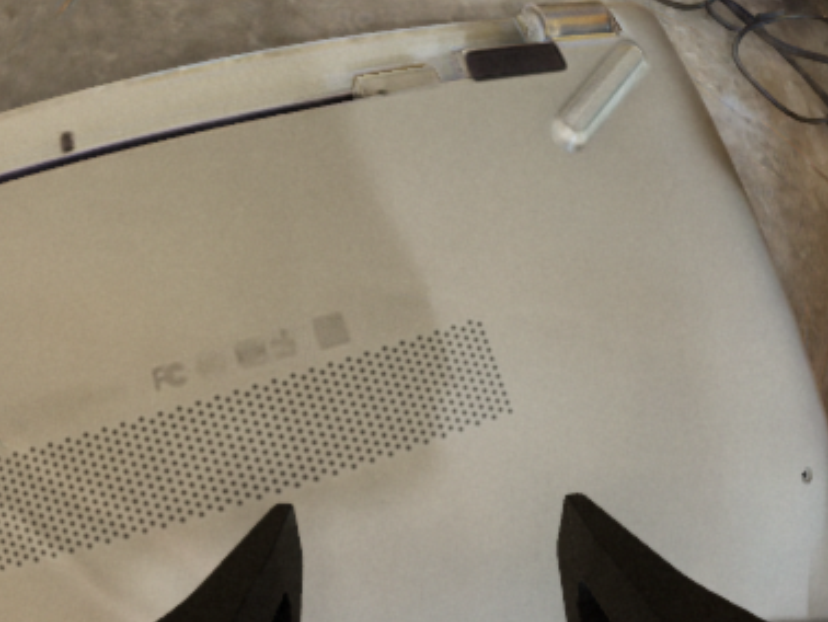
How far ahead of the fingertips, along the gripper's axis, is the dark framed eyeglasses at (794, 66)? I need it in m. roughly 0.16 m
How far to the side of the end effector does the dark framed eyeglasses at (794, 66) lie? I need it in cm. 15 cm right
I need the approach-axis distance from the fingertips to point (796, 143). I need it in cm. roughly 14 cm
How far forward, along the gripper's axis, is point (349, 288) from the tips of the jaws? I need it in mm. roughly 53 mm
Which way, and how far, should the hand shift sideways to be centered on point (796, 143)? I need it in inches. 6 in right
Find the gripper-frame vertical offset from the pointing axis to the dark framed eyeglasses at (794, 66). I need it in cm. 7 cm up
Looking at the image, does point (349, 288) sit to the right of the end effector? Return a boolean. false
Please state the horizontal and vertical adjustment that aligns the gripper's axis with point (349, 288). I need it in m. 0.02 m left, 0.02 m up
